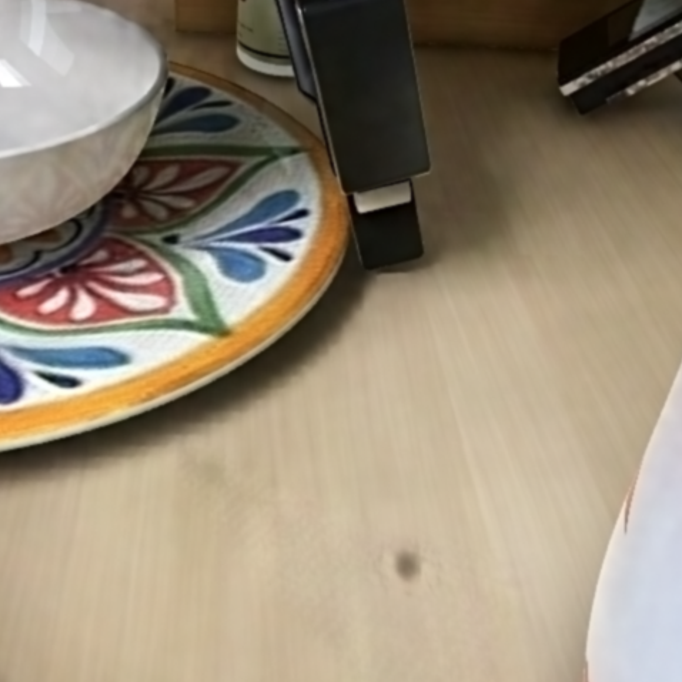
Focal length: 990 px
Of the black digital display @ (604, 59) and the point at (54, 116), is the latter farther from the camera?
no

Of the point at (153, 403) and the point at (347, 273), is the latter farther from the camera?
yes

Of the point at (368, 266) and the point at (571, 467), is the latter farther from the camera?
no

